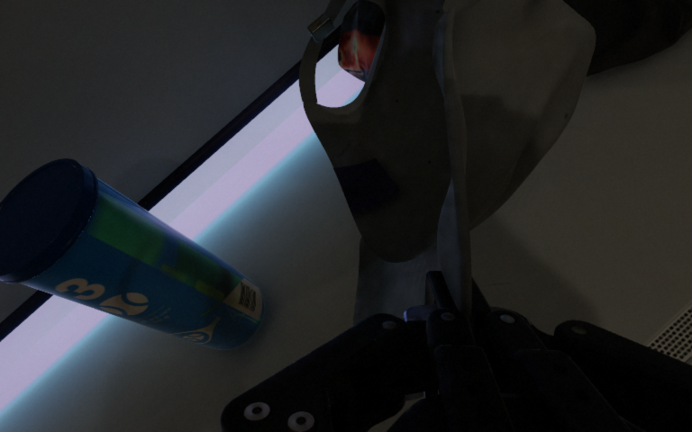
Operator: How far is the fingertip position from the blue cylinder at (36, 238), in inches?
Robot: 8.6 inches
